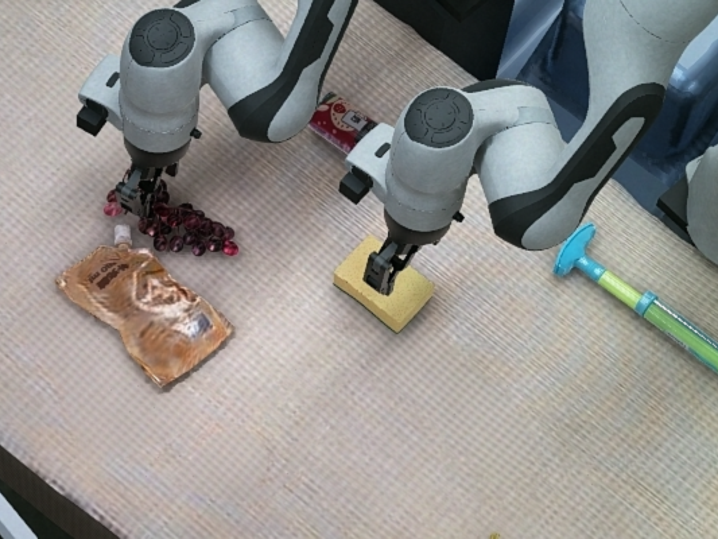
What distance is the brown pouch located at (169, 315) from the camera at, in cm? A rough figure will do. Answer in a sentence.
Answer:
It's about 358 centimeters away.
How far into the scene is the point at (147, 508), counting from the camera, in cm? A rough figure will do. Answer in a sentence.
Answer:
It's about 350 centimeters away.
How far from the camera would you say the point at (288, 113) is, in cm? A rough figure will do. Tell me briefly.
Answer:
Maybe 337 centimeters.
